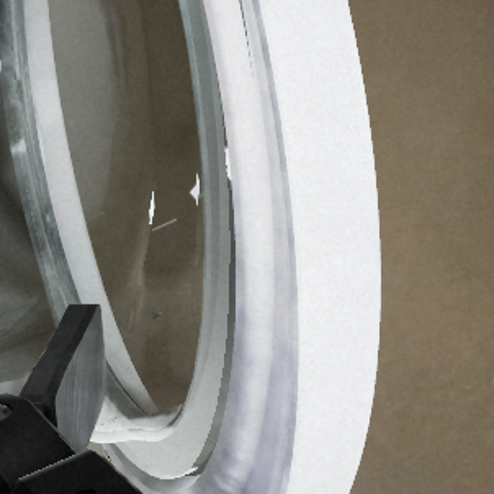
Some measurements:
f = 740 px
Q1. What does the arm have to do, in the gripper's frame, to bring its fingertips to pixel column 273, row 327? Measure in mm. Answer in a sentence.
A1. Reaching pixel column 273, row 327 means the fingers travel 6 millimeters left, 46 millimeters down and 82 millimeters forward.

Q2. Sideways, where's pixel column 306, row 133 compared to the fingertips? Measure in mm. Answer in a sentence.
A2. Laterally, pixel column 306, row 133 lies away from the gripper tips by 5 millimeters right.

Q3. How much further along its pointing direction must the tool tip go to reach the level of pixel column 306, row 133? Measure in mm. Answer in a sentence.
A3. The approach-axis offset between the TCP and pixel column 306, row 133 is 84 millimeters.

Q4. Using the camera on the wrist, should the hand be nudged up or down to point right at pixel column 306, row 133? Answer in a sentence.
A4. In the camera picture, the vertical way to aim at pixel column 306, row 133 is up.

